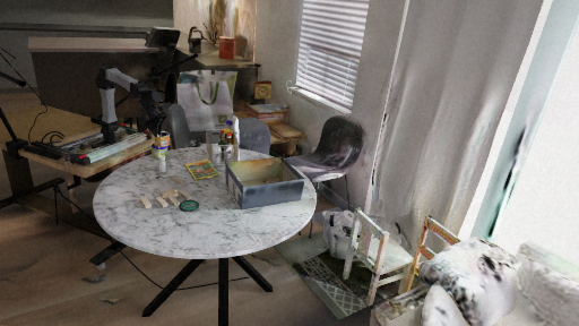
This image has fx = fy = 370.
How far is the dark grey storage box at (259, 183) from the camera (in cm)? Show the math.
Actual size ~ 37.9 cm
Opposite edges: (227, 186), (305, 179)
Apparent size = sqrt((305 - 227)**2 + (186 - 179)**2) = 78 px
Depth = focal length * actual size / apparent size = 370 * 37.9 / 78 = 179.8 cm
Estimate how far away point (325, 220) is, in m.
2.660
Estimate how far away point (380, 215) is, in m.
2.763
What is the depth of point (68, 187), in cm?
196.5
